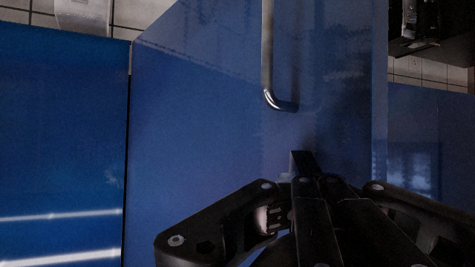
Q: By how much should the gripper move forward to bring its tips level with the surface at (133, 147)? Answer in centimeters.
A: 25.9 cm
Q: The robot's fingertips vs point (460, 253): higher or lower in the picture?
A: Higher
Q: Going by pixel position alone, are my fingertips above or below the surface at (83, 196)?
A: Above
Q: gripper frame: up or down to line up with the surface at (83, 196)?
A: Down
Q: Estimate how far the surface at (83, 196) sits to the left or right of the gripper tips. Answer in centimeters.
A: 30.4 cm to the left
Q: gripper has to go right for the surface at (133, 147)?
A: No
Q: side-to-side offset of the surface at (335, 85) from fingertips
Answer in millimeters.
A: 19 mm to the right
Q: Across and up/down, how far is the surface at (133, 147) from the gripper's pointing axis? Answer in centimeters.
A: 22.3 cm to the left, 9.2 cm down
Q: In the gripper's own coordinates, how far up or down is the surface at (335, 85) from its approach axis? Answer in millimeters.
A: 49 mm up
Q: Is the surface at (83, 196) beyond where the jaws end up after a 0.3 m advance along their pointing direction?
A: No
